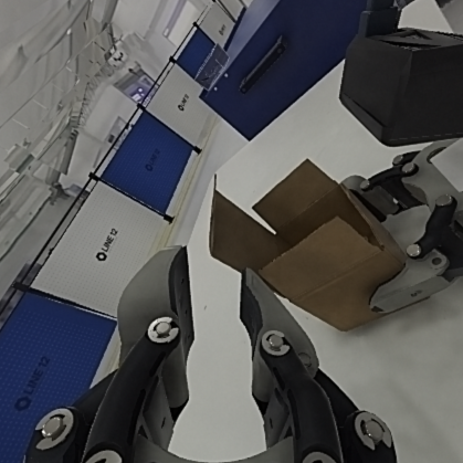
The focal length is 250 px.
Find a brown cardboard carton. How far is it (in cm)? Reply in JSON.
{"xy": [332, 271], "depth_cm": 16.7}
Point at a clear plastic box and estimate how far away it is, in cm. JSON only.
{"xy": [213, 66], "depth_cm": 64.7}
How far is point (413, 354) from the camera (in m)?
0.182
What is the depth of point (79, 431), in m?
0.065
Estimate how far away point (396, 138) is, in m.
0.100
